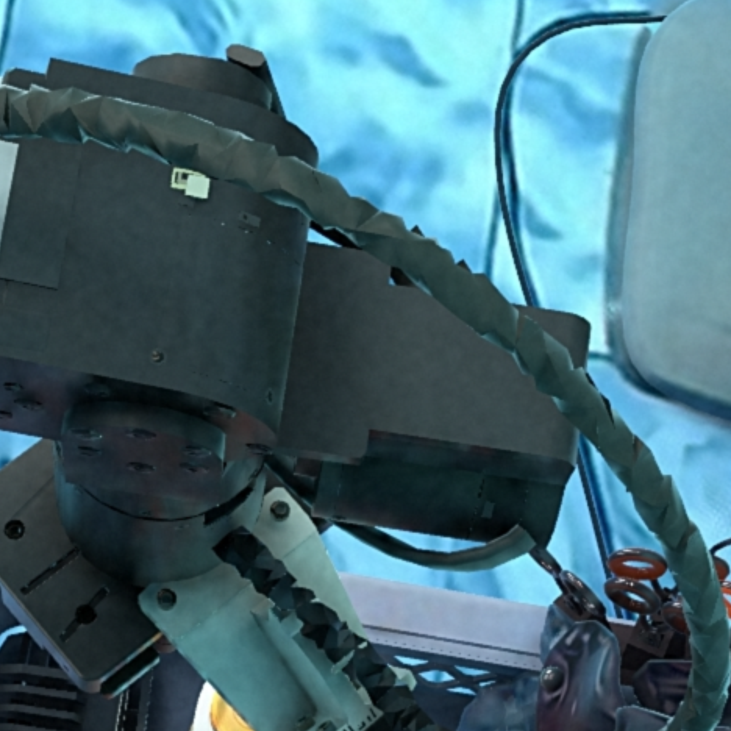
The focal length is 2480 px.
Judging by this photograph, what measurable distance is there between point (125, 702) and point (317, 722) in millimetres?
255

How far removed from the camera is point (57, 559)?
673 millimetres

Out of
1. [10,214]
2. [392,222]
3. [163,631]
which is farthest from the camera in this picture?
[163,631]

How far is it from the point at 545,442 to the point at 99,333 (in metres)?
0.118

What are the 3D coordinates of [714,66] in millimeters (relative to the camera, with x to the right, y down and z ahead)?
(272, -233, 1943)

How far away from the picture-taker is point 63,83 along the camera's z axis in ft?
1.692

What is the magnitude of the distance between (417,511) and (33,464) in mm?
136

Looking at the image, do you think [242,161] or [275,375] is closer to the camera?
[242,161]

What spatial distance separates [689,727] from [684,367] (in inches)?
53.15

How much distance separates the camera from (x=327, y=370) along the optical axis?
0.569m

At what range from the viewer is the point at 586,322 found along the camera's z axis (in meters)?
0.581

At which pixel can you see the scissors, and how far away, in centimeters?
[650, 599], 83.3 centimeters

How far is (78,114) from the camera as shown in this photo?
0.457m

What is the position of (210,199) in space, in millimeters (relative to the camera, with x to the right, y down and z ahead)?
(-32, -35, 516)

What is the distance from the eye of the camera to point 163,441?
518mm

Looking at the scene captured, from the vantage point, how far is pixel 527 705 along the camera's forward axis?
2.986ft

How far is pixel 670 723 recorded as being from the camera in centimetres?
55.9

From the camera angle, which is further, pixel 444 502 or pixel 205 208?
pixel 444 502
